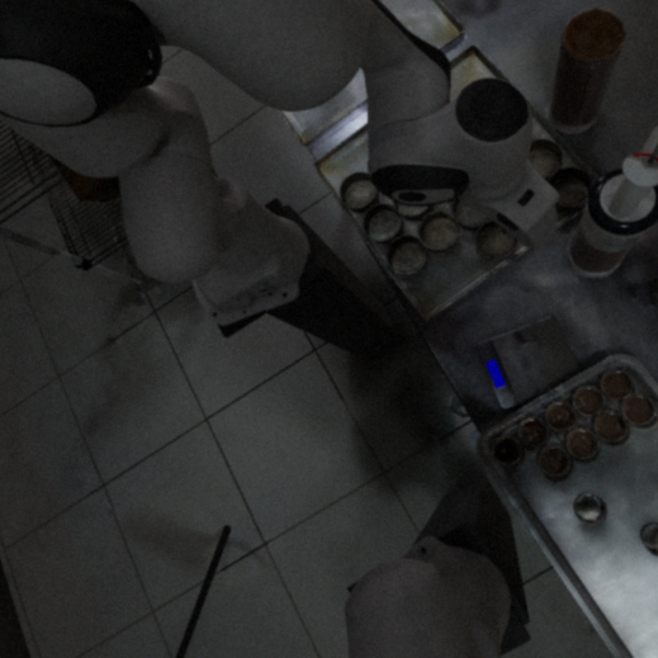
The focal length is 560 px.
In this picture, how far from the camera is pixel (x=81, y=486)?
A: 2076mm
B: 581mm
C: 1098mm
A: 2076mm
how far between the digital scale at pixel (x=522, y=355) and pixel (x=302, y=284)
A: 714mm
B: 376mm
B: 376mm
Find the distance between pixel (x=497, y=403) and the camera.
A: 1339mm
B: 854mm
B: 854mm
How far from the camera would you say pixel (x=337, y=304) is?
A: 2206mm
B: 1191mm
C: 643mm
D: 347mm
B: 1191mm
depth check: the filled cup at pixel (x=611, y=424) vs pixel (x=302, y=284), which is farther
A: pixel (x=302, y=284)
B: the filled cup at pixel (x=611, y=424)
A: pixel (x=302, y=284)
